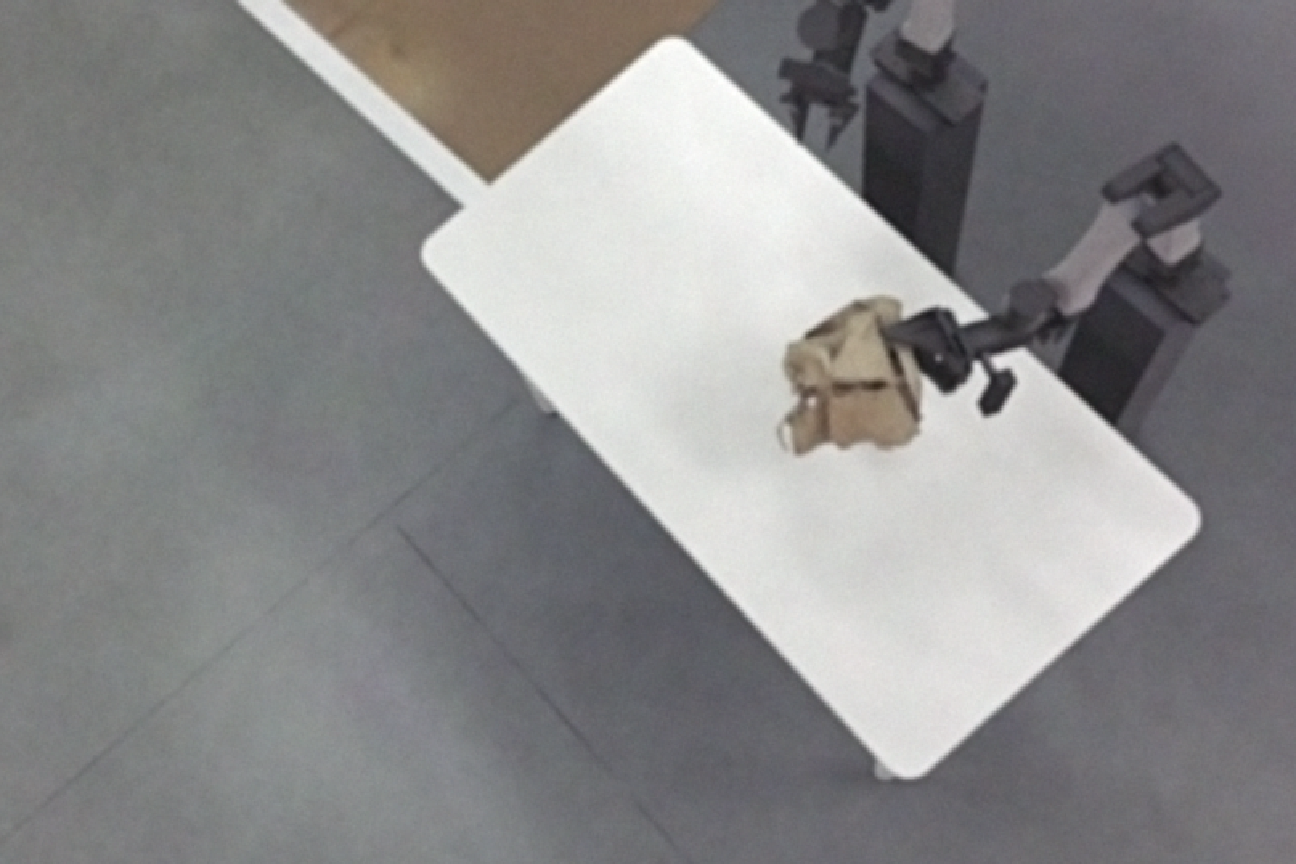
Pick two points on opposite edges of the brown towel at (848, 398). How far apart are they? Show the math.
True size ≈ 20.6 cm
Edge pixels: (843, 306), (851, 448)
Size in pixels = √((851 - 843)² + (448 - 306)²) = 142 px
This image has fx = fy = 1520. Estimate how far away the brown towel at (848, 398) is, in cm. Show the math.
Distance = focal length · true size / size in pixels = 1520 · 20.6 / 142 = 220.5 cm
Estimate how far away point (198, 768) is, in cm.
328.7
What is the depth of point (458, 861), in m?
3.111
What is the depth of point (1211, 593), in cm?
294.9
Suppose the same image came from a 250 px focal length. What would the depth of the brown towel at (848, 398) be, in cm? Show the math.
Distance = focal length · true size / size in pixels = 250 · 20.6 / 142 = 36.3 cm
